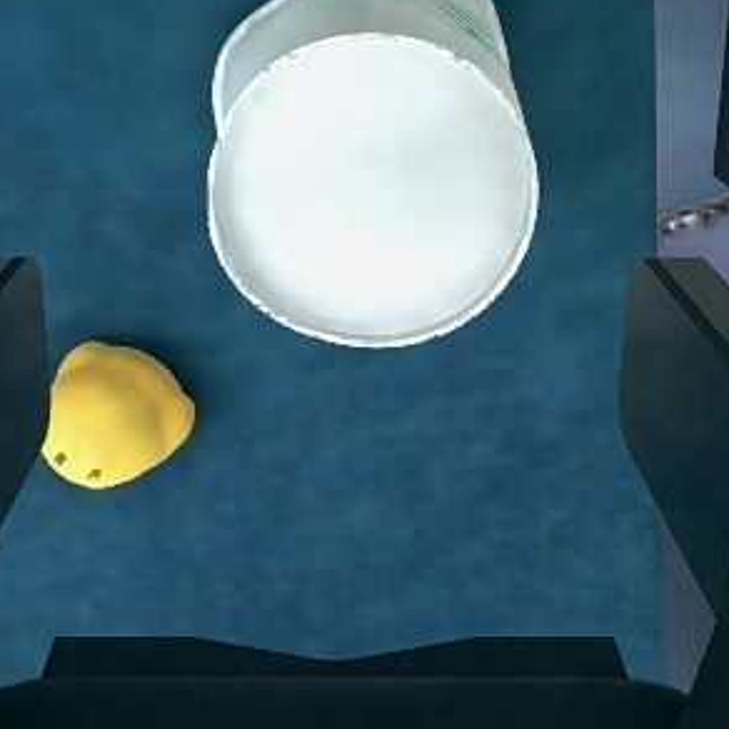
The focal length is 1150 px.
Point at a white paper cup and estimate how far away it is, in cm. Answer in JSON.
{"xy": [398, 53], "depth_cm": 17.9}
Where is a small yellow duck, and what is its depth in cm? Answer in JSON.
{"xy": [108, 440], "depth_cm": 25.3}
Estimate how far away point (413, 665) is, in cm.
6.2
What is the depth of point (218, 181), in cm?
18.5
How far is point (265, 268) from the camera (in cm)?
19.0
